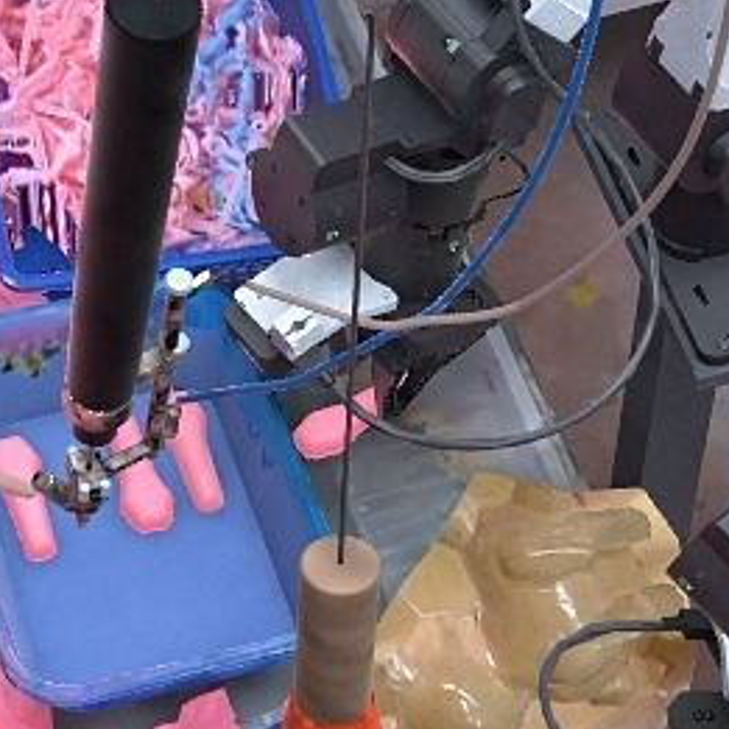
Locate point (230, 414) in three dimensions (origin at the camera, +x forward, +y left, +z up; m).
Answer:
(1.845, 0.075, -0.028)

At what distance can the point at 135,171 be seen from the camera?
1365mm

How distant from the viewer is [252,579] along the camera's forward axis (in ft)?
5.89

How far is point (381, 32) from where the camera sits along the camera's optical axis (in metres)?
2.88

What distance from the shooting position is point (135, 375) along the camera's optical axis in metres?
1.50

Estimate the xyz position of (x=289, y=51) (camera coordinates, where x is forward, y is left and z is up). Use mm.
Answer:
(1983, 45, 186)

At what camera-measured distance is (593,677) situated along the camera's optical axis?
174.4 cm

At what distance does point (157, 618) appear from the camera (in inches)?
70.02

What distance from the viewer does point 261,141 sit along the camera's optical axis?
76.72 inches

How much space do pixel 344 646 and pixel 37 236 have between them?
0.72 metres

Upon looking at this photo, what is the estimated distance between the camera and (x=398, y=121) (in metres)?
1.68

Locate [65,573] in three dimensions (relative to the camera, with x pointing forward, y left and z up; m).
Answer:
(1.795, 0.162, -0.114)

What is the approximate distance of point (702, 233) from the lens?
1904 mm
